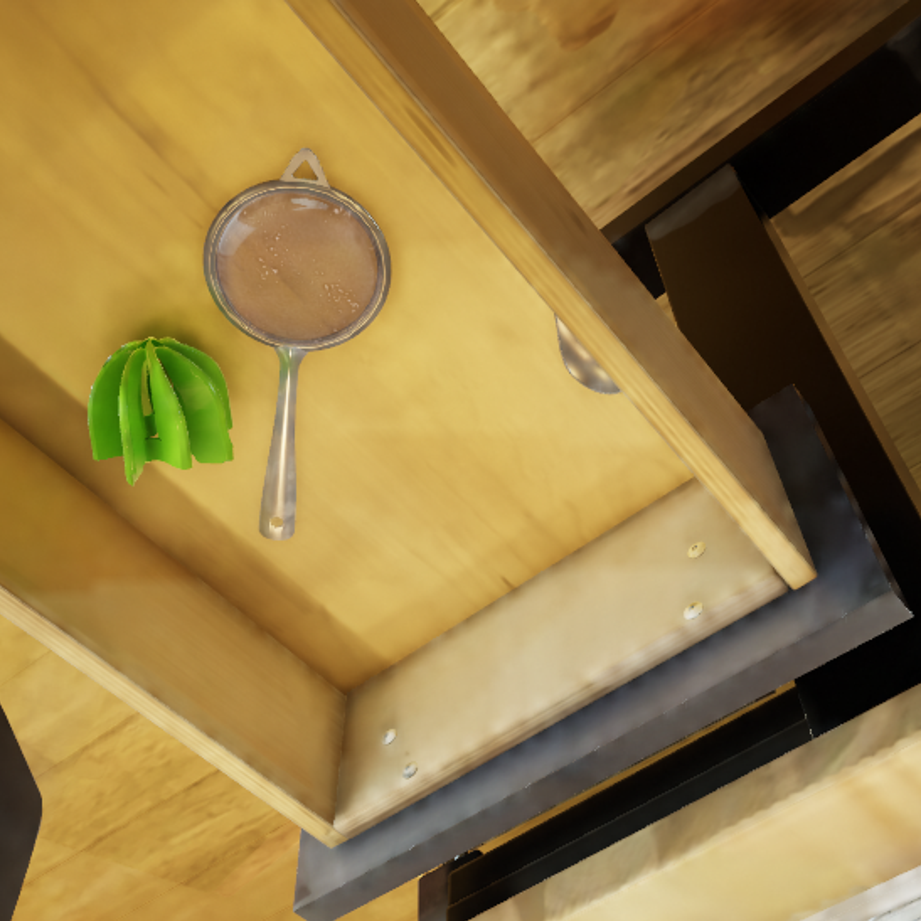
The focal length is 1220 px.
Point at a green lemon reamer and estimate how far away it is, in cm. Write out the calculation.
Location: (147, 394)
Opposite edges: (89, 424), (227, 389)
Span in pixels = sqrt((227 - 89)^2 + (424 - 389)^2) = 142 px
Real span: about 5.8 cm
Distance from the camera = focal length * real span / span in pixels = 1220 * 5.8 / 142 = 49.8 cm
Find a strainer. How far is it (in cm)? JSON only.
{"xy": [314, 244], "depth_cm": 47.8}
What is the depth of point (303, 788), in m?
0.57
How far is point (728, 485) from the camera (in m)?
0.46
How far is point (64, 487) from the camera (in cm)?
54.9
